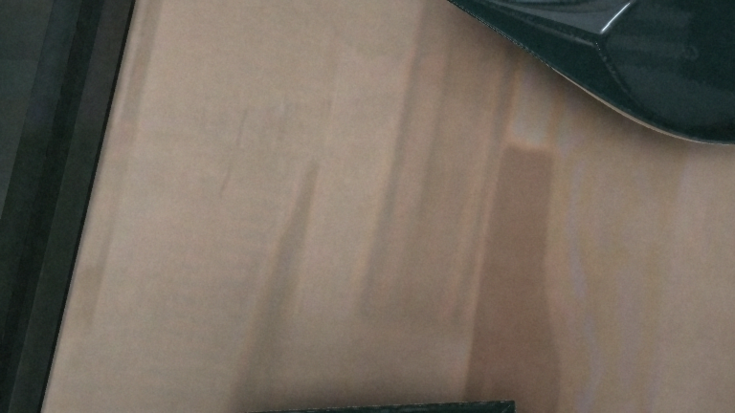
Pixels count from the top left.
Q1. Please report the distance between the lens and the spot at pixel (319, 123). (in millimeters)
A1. 177mm

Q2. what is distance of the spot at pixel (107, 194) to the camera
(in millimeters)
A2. 175mm

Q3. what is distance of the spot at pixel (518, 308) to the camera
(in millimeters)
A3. 172mm

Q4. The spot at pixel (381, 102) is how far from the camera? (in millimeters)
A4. 178mm

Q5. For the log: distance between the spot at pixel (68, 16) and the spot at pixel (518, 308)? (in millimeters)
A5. 132mm

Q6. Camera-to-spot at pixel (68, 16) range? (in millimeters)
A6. 181mm

